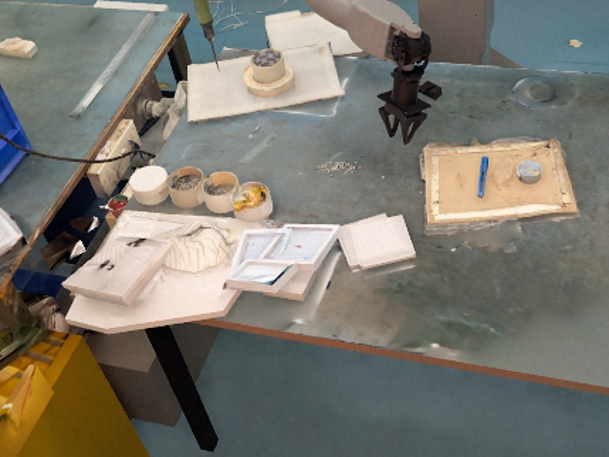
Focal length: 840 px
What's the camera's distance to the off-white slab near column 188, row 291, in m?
1.8 m
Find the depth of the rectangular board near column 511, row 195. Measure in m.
1.8 m
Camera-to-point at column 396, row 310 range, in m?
1.7 m
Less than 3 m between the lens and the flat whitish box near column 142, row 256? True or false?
true
